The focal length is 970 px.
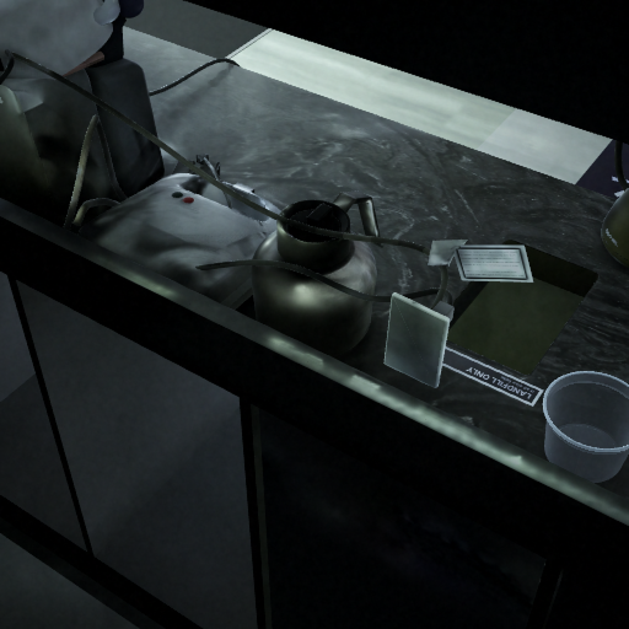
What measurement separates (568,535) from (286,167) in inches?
30.64

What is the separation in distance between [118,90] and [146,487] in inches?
35.15

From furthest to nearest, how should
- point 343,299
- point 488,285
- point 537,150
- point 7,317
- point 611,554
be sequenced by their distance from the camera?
point 537,150 → point 7,317 → point 488,285 → point 343,299 → point 611,554

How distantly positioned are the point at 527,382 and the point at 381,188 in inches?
17.30

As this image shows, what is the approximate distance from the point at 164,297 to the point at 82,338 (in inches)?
17.67

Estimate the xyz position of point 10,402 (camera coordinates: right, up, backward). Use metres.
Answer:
(-0.685, -0.198, -2.178)

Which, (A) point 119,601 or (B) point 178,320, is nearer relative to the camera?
(B) point 178,320

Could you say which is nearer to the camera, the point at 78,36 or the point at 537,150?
the point at 78,36

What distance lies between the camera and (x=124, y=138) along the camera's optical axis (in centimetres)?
140.8

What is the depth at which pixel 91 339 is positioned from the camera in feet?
5.26

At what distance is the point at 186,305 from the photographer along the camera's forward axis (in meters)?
1.17

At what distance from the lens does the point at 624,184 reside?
142.3cm

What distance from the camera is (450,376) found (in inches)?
47.93

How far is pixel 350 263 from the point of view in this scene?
3.876 ft

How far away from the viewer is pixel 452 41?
731 mm

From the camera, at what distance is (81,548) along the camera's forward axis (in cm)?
190.3

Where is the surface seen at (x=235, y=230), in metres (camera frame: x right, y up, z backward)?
(-0.105, 0.112, -1.284)
